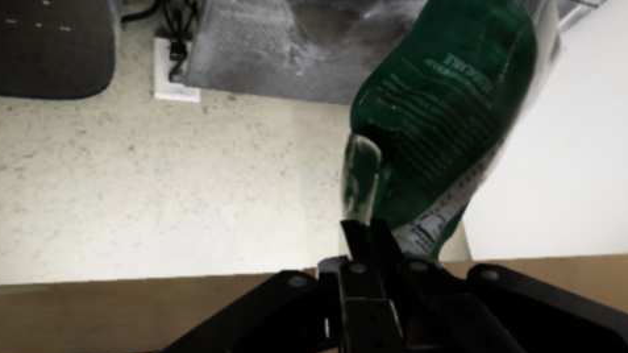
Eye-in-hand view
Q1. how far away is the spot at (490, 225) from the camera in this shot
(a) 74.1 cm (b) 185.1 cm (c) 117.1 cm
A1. (a)

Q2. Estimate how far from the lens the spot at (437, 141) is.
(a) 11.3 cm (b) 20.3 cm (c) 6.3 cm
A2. (b)

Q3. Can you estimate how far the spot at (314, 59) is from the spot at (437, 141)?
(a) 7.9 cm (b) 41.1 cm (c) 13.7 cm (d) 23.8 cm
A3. (b)

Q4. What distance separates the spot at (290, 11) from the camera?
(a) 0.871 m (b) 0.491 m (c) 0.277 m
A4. (b)

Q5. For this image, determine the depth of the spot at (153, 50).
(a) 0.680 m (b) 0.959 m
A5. (a)

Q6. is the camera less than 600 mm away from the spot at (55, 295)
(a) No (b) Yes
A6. (b)

